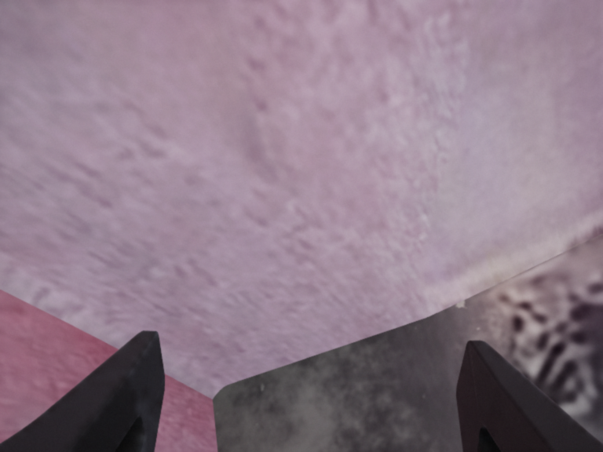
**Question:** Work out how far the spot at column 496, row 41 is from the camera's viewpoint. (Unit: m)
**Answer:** Depth: 0.244 metres.

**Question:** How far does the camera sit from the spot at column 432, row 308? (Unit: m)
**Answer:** Looks like 0.374 metres.

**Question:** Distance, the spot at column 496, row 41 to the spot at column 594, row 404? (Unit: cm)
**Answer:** Close to 20.4 centimetres.

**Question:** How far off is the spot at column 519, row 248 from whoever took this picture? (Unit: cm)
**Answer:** It's 35.0 centimetres away.

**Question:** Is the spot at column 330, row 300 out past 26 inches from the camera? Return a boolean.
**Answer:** false

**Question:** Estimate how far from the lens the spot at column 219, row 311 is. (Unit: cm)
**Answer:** Its depth is about 34.2 centimetres.

